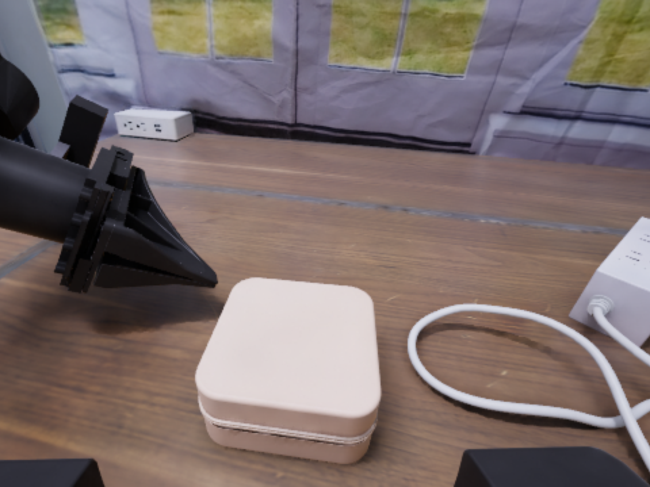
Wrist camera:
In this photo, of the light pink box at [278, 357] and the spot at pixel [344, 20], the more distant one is the spot at pixel [344, 20].
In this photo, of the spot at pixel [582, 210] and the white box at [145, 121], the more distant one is the white box at [145, 121].
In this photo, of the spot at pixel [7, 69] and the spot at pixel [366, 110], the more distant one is the spot at pixel [366, 110].
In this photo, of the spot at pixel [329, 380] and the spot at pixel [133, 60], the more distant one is the spot at pixel [133, 60].
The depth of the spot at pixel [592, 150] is 64.0 cm.
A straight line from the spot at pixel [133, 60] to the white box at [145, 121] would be 12.3 cm long.
